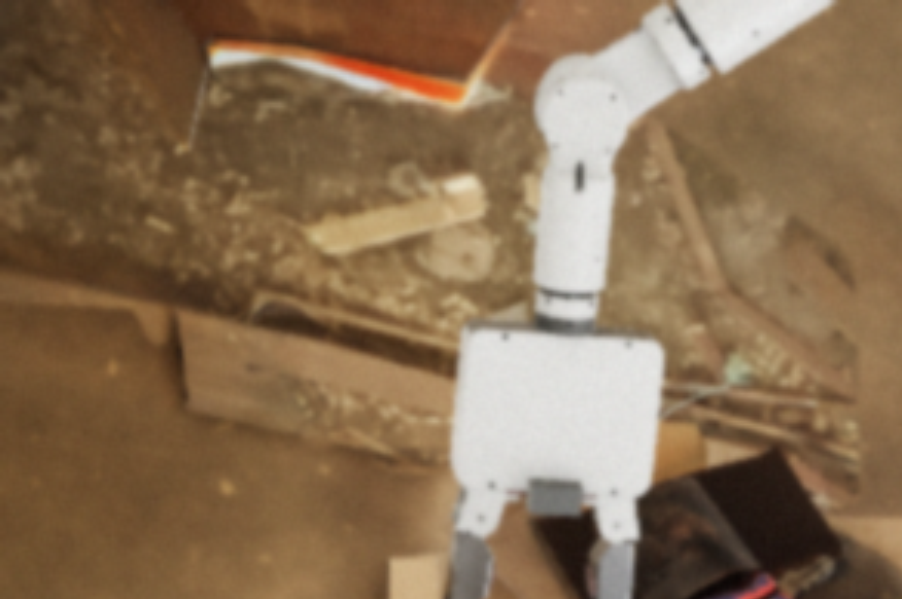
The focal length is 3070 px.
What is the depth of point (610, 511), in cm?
241.0
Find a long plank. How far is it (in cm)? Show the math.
Location: (412, 421)
Edge pixels: (303, 434), (323, 343)
Size in the image = √((323 − 303)² + (434 − 343)²) = 93 px
True size ≈ 11.8 cm
Distance from the camera = focal length × true size / size in the image = 3070 × 11.8 / 93 = 389.5 cm
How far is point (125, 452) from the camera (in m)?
3.622
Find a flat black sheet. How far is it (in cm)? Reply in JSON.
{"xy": [752, 489], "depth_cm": 267.1}
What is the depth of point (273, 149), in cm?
385.9
